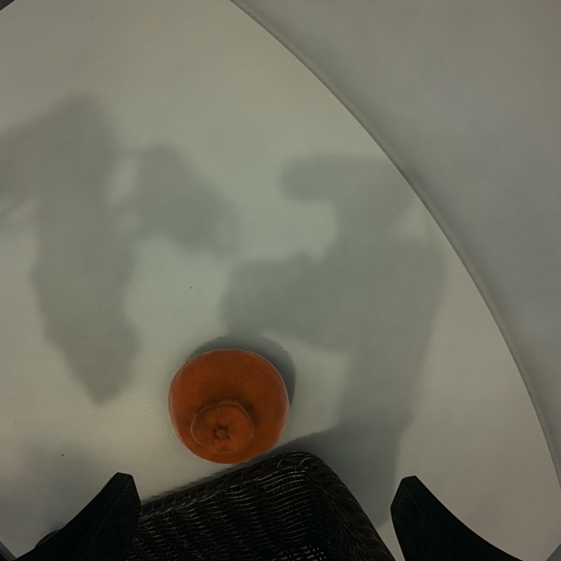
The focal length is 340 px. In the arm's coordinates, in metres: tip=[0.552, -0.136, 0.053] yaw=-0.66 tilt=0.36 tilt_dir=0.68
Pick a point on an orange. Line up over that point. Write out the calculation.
Orange: pixel (248, 407)
Spot straight below the gripper: (248, 429)
Error right in the picture ≈ 0.000 m
Error up in the picture ≈ 0.010 m
Picture right, in the arm's axes = (cos(yaw), sin(yaw)) = (cos(-0.66), sin(-0.66)) = (0.790, -0.613)
Picture up, in the arm's axes = (-sin(yaw), cos(yaw)) = (0.613, 0.790)
Move = error right × picture right + error up × picture up = 0.000 × (0.790, -0.613) + 0.010 × (0.613, 0.790) = (0.006, 0.008) m
Target = tip + move = (0.552, -0.136) + (0.006, 0.008) = (0.558, -0.128) m
Length of the move = √(0.006² + 0.008²) = 0.010 m
Lined up before moving (within 0.02 m)? 0.010 < 0.02, so yes
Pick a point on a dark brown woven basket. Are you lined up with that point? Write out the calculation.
Dark brown woven basket: pixel (355, 541)
Spot straight below the gripper: (248, 429)
Error right in the picture ≈ 0.067 m
Error up in the picture ≈ -0.083 m
Picture right, in the arm's axes = (cos(yaw), sin(yaw)) = (cos(-0.66), sin(-0.66)) = (0.790, -0.613)
Picture up, in the arm's axes = (-sin(yaw), cos(yaw)) = (0.613, 0.790)
Move = error right × picture right + error up × picture up = 0.067 × (0.790, -0.613) + (-0.083) × (0.613, 0.790) = (0.002, -0.107) m
Target = tip + move = (0.552, -0.136) + (0.002, -0.107) = (0.554, -0.243) m
Length of the move = √(0.002² + (-0.107)²) = 0.107 m
Lined up (within 0.02 m)? 0.107 ≥ 0.02, so no
